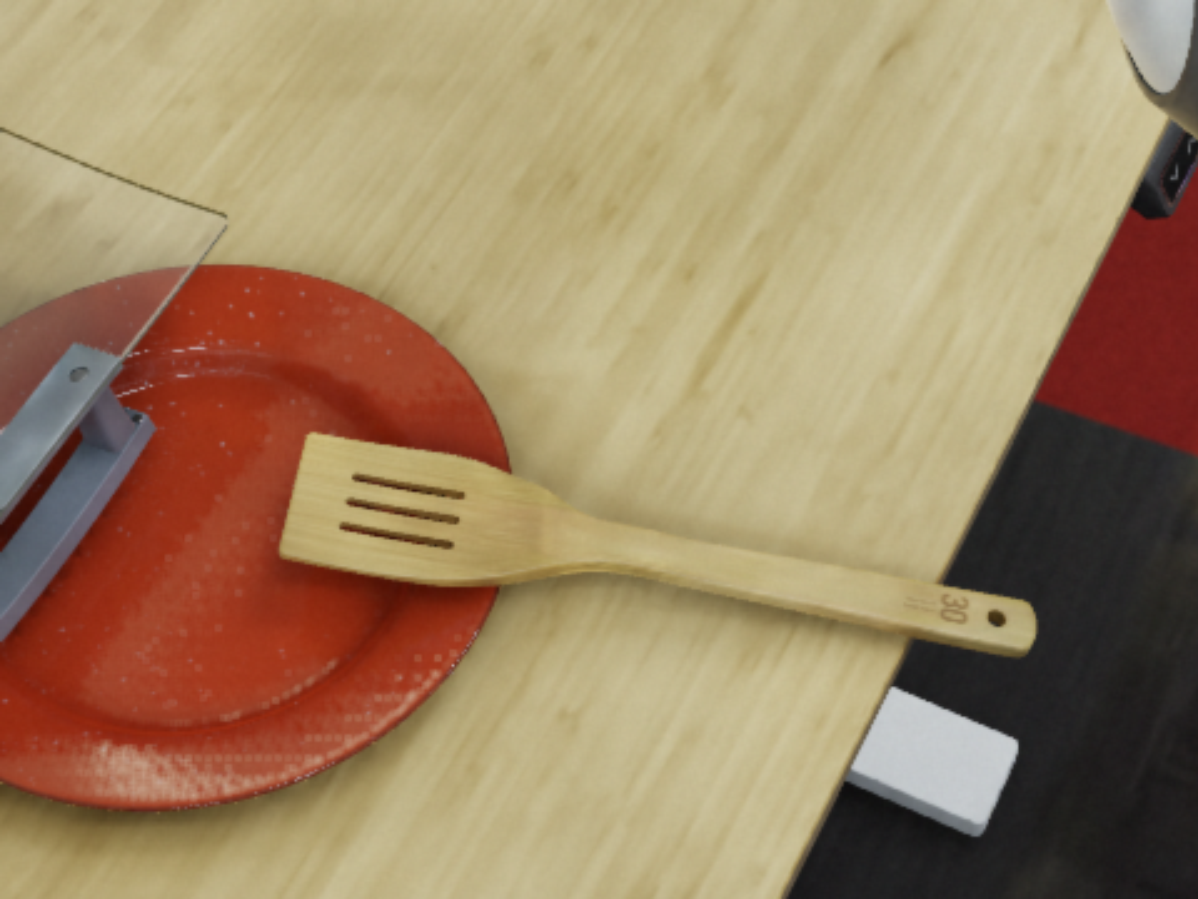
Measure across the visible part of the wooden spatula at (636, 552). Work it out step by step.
Real size ≈ 29.9 cm
Edges: (292, 495), (1035, 619)
Size in the image = √((1035 - 292)² + (619 - 495)²) = 753 px
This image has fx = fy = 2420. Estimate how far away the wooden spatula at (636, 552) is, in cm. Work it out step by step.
Distance from the camera = focal length · real size / size in the image = 2420 · 29.9 / 753 = 96.1 cm
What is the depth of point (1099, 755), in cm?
183.1
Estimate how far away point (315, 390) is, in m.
1.02
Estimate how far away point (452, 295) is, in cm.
105.8
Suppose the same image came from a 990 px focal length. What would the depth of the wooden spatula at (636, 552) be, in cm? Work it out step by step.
Distance from the camera = focal length · real size / size in the image = 990 · 29.9 / 753 = 39.3 cm
